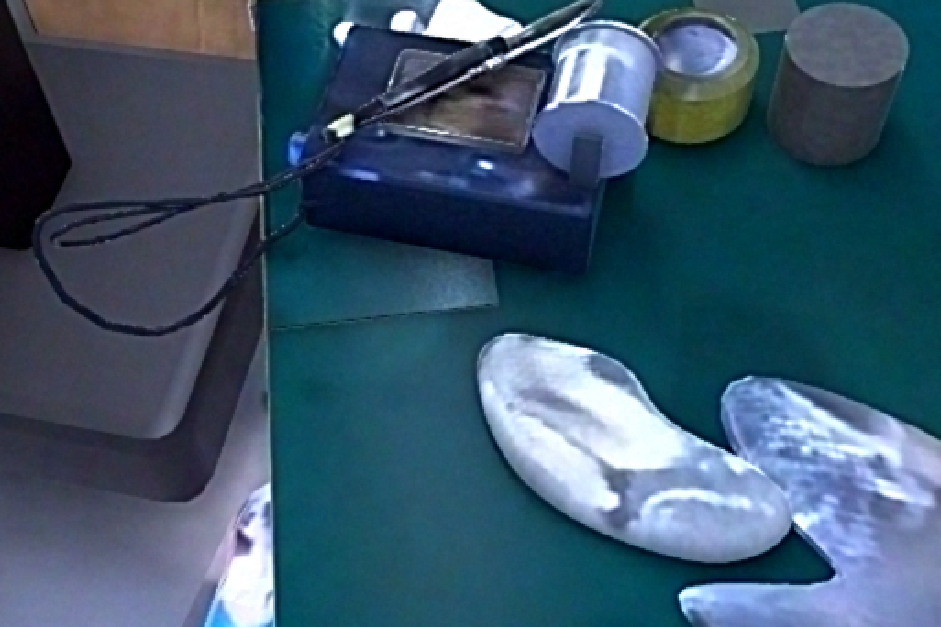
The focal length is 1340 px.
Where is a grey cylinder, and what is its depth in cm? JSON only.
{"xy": [813, 85], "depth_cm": 88.1}
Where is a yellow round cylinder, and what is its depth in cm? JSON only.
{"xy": [668, 120], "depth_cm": 93.9}
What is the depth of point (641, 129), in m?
0.804
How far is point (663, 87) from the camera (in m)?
0.922
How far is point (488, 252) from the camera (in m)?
0.898
